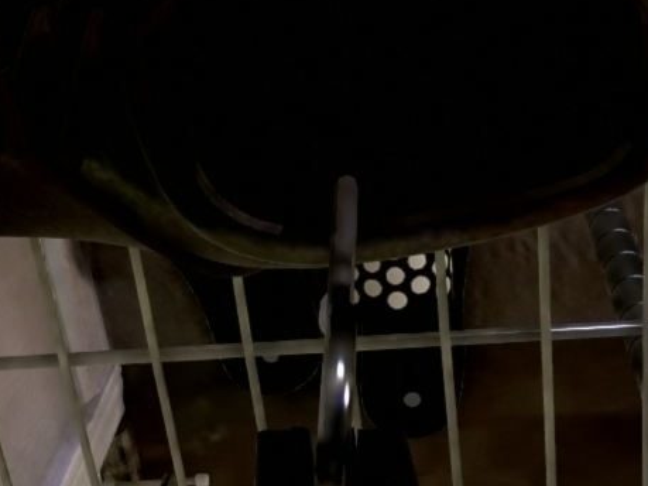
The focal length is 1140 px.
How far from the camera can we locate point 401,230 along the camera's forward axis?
0.792 feet

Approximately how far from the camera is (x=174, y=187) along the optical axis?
21.7cm

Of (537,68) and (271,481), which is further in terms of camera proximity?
(537,68)

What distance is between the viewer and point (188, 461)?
3.619ft

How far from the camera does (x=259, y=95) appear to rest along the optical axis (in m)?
0.279

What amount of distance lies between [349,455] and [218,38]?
16.3 centimetres

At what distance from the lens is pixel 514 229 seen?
0.234 meters

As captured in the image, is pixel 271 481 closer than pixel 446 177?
Yes

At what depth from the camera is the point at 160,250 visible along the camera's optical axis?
0.246m

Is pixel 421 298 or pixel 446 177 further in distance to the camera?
pixel 421 298

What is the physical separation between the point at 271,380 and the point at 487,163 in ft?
2.501

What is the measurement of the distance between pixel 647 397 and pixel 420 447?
2.435ft

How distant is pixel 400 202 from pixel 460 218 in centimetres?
4.8

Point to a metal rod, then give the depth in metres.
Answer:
[342, 345], 0.131 metres

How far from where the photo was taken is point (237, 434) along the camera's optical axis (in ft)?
3.560

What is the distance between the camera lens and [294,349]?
0.353 metres

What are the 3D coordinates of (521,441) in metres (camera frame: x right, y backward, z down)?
(0.184, -1.064, 0.185)

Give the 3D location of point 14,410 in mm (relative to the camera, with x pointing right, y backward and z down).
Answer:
(-231, -847, 125)
